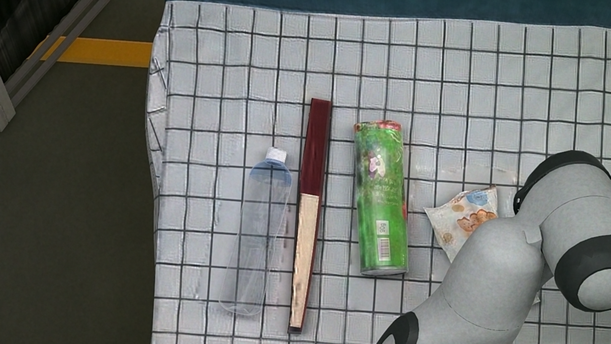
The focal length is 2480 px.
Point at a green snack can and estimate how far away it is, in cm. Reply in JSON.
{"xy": [373, 175], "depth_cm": 337.8}
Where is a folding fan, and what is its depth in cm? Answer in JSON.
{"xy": [315, 148], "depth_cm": 343.5}
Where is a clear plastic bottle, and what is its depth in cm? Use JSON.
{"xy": [253, 230], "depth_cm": 336.8}
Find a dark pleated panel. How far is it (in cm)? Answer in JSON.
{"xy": [24, 27], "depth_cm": 385.9}
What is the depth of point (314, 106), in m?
3.448
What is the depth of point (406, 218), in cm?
339.1
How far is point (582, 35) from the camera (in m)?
3.489
